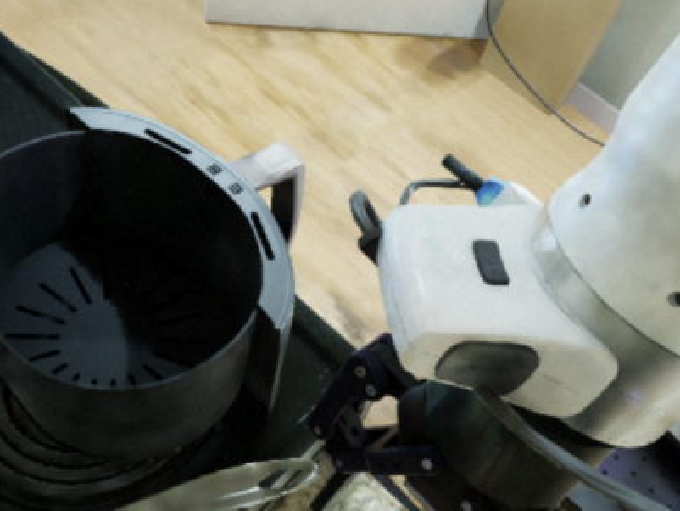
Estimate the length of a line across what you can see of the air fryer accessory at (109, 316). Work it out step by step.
Real span: about 12.9 cm
Opposite edges: (58, 368), (172, 254)
Span in pixels = sqrt((172 - 58)^2 + (368 - 254)^2) = 161 px
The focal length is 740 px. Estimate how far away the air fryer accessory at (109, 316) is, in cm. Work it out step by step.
Depth = focal length * real span / span in pixels = 740 * 12.9 / 161 = 59.3 cm
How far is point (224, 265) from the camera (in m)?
0.595
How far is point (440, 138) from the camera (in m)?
2.272
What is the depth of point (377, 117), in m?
2.253
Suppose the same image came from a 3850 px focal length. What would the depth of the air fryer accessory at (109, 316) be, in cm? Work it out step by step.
Depth = focal length * real span / span in pixels = 3850 * 12.9 / 161 = 308.5 cm
